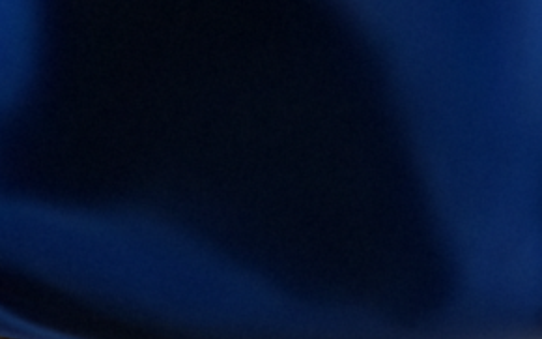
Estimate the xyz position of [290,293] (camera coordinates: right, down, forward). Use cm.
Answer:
(0.1, 0.7, 6.8)

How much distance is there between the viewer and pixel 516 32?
0.056 meters

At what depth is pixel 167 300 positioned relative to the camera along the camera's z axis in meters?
0.072

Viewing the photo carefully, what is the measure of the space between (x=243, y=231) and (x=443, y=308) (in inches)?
0.44

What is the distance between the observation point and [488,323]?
66 millimetres

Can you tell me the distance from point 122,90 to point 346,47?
0.045 ft

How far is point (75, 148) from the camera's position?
69 millimetres

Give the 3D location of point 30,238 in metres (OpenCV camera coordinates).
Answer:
(-0.014, 0.004, 0.073)

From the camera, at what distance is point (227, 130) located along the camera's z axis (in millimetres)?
64

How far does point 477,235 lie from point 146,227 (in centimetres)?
1.9

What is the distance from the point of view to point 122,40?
67mm

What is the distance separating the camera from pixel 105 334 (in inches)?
3.10

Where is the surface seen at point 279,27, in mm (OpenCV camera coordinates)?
(0, -7, 61)

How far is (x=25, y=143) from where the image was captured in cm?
7.1

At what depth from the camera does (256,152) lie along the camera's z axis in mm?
63
